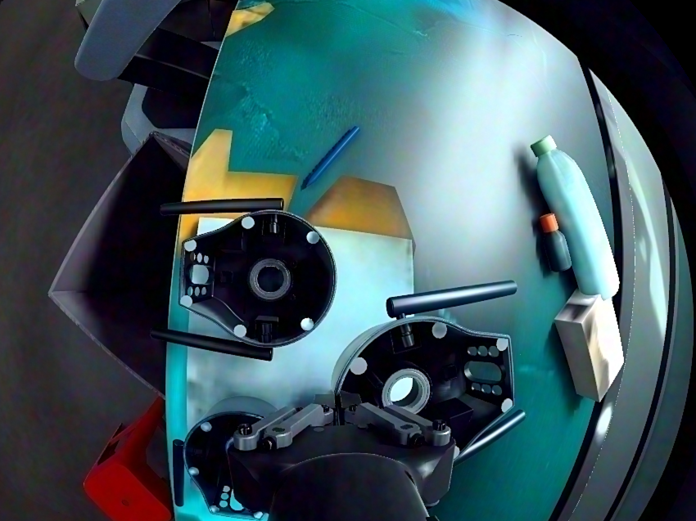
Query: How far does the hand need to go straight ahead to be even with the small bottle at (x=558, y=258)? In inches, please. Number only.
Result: 5.9
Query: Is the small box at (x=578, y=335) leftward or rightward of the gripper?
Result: right
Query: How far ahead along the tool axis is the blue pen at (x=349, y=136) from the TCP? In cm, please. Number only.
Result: 11.2
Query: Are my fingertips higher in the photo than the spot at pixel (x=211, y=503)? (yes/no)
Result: yes
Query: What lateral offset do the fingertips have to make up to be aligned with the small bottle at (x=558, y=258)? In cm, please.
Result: right 35.0
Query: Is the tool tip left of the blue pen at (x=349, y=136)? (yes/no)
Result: yes
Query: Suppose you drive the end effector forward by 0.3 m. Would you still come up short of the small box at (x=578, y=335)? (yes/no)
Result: no
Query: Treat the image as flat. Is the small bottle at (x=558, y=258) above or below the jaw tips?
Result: above
